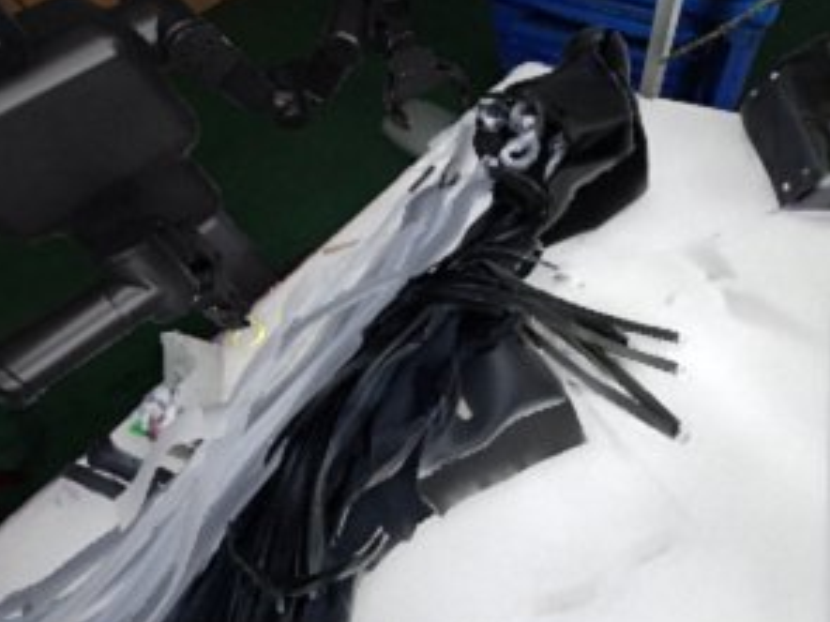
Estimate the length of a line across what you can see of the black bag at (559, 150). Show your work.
Actual size ~ 31.9 cm
Edge pixels: (500, 191), (637, 98)
Apparent size = sqrt((637 - 500)**2 + (191 - 98)**2) = 166 px
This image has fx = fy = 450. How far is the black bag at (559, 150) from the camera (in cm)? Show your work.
Distance = focal length * actual size / apparent size = 450 * 31.9 / 166 = 86.5 cm
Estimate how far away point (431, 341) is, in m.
0.70
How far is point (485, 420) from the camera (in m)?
0.61
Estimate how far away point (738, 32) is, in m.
1.13
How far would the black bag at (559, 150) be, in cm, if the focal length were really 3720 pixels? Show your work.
Distance = focal length * actual size / apparent size = 3720 * 31.9 / 166 = 714.9 cm
